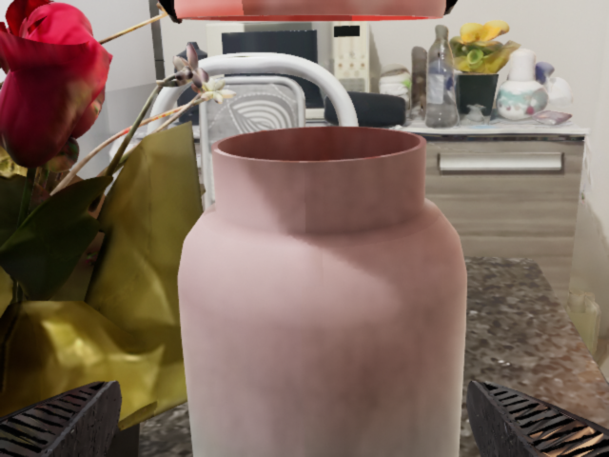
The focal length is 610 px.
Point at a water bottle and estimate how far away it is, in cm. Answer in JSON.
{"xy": [328, 304], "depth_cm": 17.1}
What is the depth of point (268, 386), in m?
0.180
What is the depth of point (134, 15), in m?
1.773
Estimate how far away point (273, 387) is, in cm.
17.9
